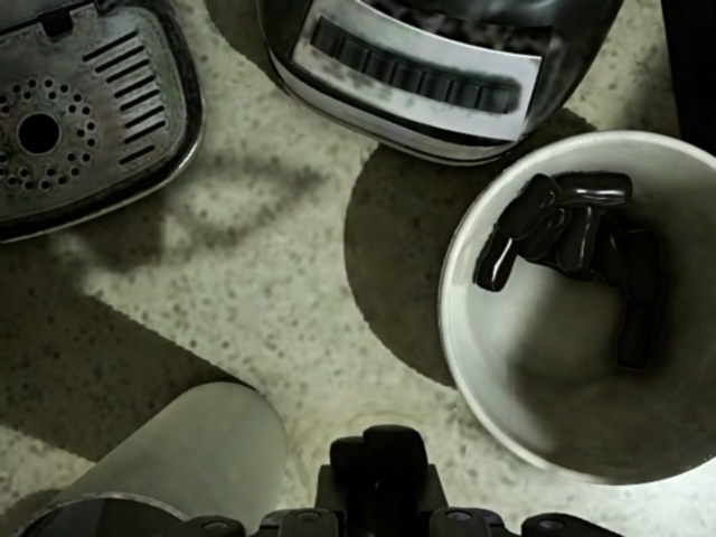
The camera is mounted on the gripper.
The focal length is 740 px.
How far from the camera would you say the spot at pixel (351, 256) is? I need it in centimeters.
40.4 cm.

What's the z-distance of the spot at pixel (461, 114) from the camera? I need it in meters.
0.328 m.

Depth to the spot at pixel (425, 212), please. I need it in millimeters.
403 mm.

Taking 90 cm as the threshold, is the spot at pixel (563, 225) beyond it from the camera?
No.

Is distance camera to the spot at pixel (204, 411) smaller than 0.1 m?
No.

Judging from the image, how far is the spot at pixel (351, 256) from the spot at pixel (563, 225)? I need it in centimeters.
11.2 cm.

